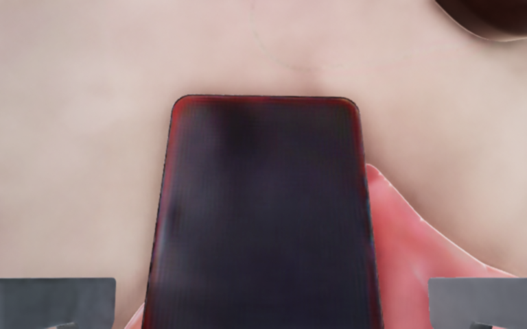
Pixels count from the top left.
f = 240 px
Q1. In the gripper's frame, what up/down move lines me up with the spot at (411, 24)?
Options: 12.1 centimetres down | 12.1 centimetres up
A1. 12.1 centimetres up

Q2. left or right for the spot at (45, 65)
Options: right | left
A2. left

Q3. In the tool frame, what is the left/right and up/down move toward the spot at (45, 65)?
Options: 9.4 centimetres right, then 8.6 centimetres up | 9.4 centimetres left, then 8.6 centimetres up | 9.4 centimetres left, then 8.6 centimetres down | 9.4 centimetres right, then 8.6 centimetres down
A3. 9.4 centimetres left, then 8.6 centimetres up

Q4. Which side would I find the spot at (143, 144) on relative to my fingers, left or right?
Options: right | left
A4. left

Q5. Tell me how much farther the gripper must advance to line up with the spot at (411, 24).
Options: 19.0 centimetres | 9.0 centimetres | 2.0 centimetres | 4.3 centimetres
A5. 4.3 centimetres

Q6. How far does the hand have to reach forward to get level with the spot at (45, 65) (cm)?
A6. 1.9 centimetres

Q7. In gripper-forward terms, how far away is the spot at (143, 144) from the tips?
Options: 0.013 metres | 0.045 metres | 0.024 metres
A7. 0.024 metres

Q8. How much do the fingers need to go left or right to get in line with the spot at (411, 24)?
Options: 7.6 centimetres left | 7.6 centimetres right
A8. 7.6 centimetres right

